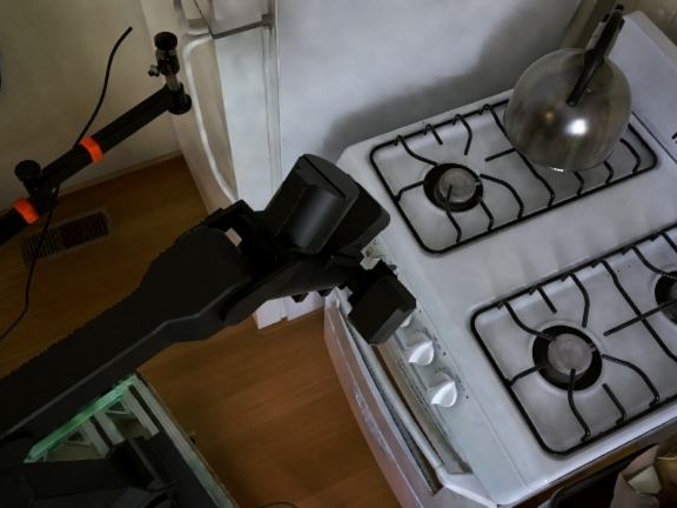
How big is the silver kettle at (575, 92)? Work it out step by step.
Actual size ≈ 18.2 cm
Edges: (550, 53), (613, 149)
Size in the image = √((613 − 550)² + (149 − 53)²) = 115 px
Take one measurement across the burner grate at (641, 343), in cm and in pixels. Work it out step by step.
Actual size ≈ 22.7 cm
Edges: (598, 257), (671, 403)
Size in the image = √((671 − 598)² + (403 − 257)²) = 163 px
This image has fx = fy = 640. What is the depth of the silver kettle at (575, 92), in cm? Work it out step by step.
Distance = focal length × actual size / size in the image = 640 × 18.2 / 115 = 101.3 cm
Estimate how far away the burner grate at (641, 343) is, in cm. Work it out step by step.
Distance = focal length × actual size / size in the image = 640 × 22.7 / 163 = 89.1 cm
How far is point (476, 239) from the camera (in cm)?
101.1
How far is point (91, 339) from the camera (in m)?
0.454
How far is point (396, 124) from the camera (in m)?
1.271
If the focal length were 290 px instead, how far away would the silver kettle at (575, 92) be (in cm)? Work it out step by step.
Distance = focal length × actual size / size in the image = 290 × 18.2 / 115 = 45.9 cm
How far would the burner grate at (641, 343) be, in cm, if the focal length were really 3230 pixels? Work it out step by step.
Distance = focal length × actual size / size in the image = 3230 × 22.7 / 163 = 449.8 cm
